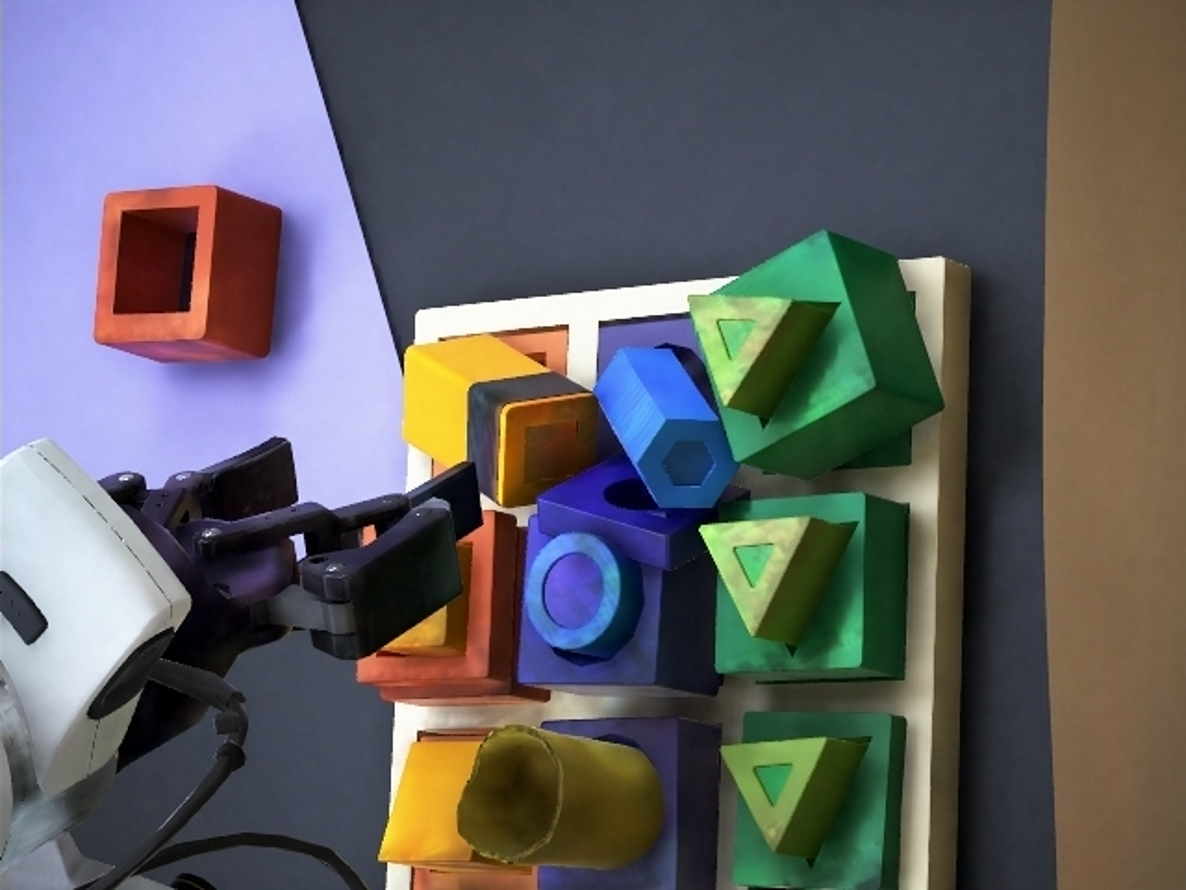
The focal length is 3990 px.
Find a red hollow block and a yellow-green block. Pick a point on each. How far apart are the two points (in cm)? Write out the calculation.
Red hollow block: at (230, 306), depth ≈ 140.9 cm
Yellow-green block: at (801, 796), depth ≈ 121.4 cm
Offset across the image ≈ 24.7 cm
Depth offset = 140.9 − 121.4 = 19.5 cm
Straight-line distance = √(offset across the image² + depth offset²) = √(24.7² + 19.5²) = 31.5 cm
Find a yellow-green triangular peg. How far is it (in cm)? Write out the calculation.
Pixel: (736, 345)
Edges: (756, 415), (761, 296)
Apparent size = √((761 − 756)² + (415 − 296)²) = 119 px
Actual size ≈ 3.8 cm
Distance from the camera = focal length × actual size ÷ apparent size = 3990 × 3.8 ÷ 119 = 127.4 cm
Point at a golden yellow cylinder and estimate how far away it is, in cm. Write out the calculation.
Pixel: (605, 805)
Edges: (465, 784), (663, 822)
Apparent size = √((663 − 465)² + (822 − 784)²) = 202 px
Actual size ≈ 6.4 cm
Distance from the camera = focal length × actual size ÷ apparent size = 3990 × 6.4 ÷ 202 = 126.4 cm
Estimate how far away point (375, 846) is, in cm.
136.8
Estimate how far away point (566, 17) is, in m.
1.376
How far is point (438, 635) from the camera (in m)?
1.286
